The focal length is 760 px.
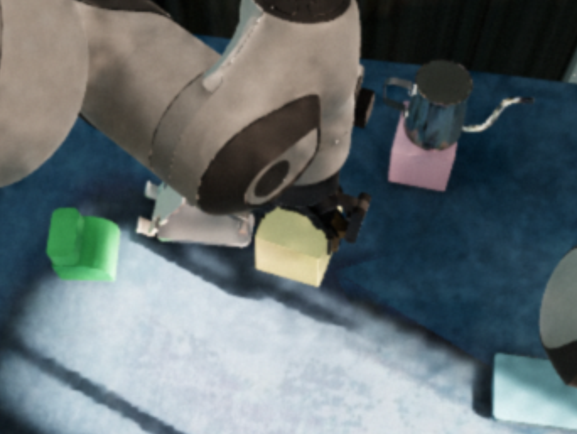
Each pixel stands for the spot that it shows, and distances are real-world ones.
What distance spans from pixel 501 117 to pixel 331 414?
1.490 feet

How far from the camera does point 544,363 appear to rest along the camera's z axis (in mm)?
805

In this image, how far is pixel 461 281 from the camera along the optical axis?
0.87 meters

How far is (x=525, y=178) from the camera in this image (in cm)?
93.5

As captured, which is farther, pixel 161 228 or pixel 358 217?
pixel 161 228

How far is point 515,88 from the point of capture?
3.300ft

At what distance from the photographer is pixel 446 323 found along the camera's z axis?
2.756 feet

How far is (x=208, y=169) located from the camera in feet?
1.59

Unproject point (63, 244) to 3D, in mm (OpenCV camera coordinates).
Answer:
(-245, 30, 831)

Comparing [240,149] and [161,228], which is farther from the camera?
[161,228]

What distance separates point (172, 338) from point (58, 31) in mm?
572

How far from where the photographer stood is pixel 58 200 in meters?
0.93

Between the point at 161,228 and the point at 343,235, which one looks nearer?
the point at 343,235

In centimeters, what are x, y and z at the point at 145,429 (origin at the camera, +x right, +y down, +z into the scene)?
(-14.8, 22.1, 78.5)

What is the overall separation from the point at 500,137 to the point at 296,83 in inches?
21.13

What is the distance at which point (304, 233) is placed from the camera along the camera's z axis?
758 mm

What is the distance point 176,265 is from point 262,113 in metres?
0.42
